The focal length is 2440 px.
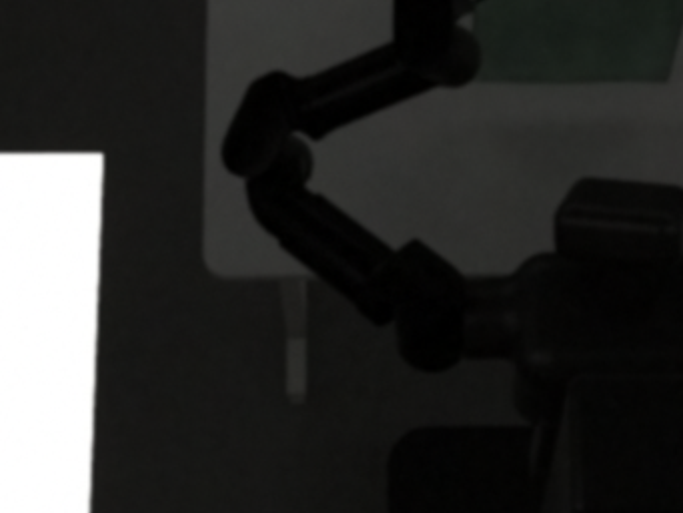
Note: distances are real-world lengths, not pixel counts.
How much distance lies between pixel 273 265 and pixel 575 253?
0.86 metres

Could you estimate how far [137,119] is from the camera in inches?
177.85

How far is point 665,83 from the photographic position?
11.971 feet

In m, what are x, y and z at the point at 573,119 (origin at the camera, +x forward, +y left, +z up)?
(3.688, -0.347, 0.205)

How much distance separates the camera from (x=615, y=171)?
3.66m

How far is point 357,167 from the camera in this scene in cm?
367.0

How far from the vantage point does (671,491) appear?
2706 millimetres

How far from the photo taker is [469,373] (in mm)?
4342

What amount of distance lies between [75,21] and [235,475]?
93.4 centimetres

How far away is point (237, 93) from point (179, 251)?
2.507 ft

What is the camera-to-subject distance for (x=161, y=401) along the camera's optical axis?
433.4 cm

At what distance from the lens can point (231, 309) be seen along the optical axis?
4.39 m

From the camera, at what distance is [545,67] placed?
3.60 metres

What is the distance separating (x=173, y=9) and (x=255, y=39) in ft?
2.87

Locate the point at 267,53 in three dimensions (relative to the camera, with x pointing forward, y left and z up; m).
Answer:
(3.736, 0.113, 0.310)

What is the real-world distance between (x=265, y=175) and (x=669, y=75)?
86.1 centimetres

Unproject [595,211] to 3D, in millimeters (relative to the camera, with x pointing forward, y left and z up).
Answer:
(2820, -291, 51)
